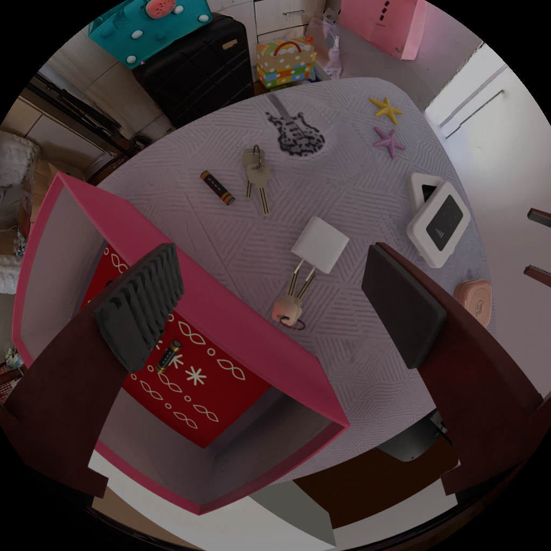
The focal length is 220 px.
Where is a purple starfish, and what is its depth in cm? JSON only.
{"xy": [388, 139], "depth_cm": 19.0}
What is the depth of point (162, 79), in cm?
36.0
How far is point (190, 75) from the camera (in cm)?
40.3
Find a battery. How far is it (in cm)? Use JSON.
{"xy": [164, 359], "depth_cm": 18.9}
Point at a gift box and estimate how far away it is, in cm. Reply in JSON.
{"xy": [296, 56], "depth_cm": 57.2}
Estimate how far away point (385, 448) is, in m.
0.50
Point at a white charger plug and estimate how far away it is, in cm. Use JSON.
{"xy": [315, 245], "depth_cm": 18.3}
